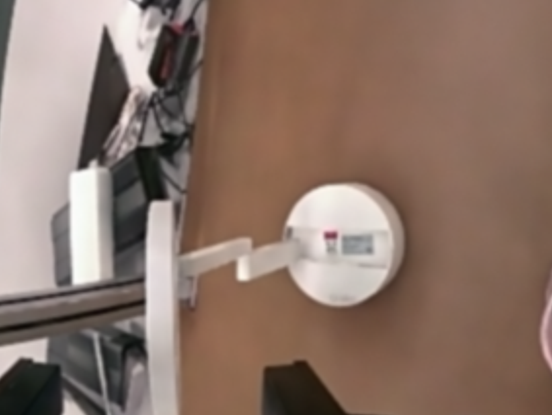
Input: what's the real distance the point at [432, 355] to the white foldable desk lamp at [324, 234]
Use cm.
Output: approx. 16.5 centimeters
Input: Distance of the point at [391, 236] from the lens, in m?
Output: approx. 0.383 meters
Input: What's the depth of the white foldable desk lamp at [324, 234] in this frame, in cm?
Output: approx. 43.3 centimeters
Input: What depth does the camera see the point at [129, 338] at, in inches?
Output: approx. 25.5 inches
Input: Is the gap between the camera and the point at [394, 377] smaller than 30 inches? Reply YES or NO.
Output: YES
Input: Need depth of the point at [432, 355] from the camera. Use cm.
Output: approx. 40.0 centimeters
